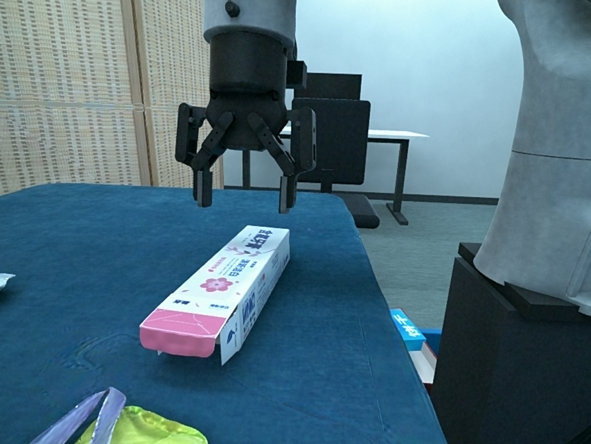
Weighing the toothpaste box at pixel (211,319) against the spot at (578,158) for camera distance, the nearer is the toothpaste box at pixel (211,319).
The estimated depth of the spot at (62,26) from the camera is 97.7cm.
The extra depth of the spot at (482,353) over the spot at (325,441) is 20.0cm.
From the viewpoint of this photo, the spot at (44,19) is 95.8cm away.
